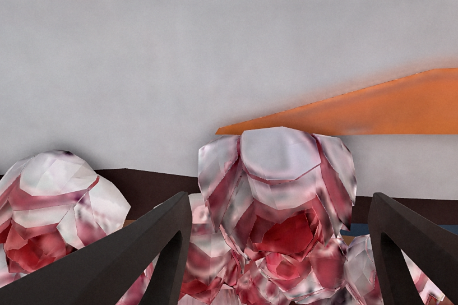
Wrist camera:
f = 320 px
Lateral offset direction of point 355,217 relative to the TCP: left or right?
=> Right
